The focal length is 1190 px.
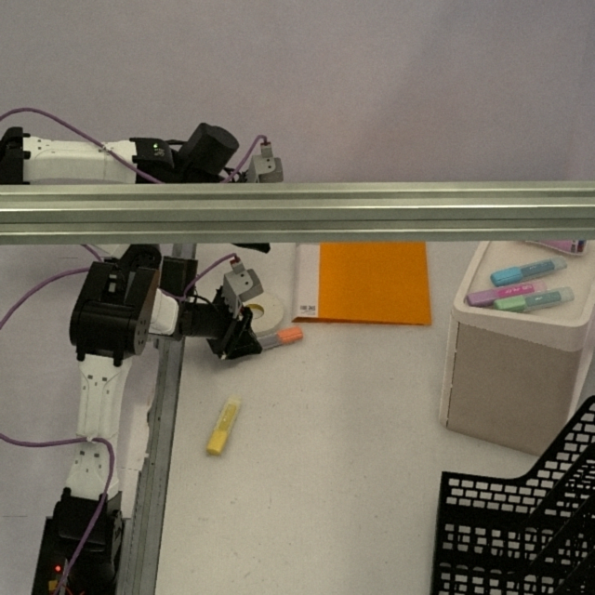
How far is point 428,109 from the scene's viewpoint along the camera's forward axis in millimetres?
2247

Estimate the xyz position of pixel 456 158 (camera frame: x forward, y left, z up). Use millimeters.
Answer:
(2319, -312, 272)

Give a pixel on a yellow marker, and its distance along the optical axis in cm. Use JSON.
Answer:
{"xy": [231, 403], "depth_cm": 190.9}

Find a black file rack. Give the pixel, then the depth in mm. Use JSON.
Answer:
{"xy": [562, 571], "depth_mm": 1678}

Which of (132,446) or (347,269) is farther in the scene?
(347,269)

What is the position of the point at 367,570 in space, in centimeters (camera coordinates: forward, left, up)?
(168.6, -10.0, -38.8)

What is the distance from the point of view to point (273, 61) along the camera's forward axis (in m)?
2.186

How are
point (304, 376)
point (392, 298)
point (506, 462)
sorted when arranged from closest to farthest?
point (506, 462), point (304, 376), point (392, 298)

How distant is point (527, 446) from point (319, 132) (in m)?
0.773

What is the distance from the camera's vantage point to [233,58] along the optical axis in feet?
7.159

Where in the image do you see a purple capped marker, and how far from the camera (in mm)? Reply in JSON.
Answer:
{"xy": [507, 291], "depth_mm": 1742}

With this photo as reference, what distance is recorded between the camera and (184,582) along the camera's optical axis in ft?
5.483

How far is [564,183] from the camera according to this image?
805mm

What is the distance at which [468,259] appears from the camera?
221.2cm

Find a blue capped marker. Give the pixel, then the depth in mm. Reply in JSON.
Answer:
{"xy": [531, 271], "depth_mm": 1778}

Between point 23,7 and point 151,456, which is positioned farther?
point 23,7

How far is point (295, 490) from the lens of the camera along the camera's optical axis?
179.7cm

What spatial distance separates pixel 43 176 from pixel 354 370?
0.602m

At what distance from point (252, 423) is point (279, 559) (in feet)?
0.880

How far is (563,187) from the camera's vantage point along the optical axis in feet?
2.631

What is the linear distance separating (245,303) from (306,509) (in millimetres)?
464
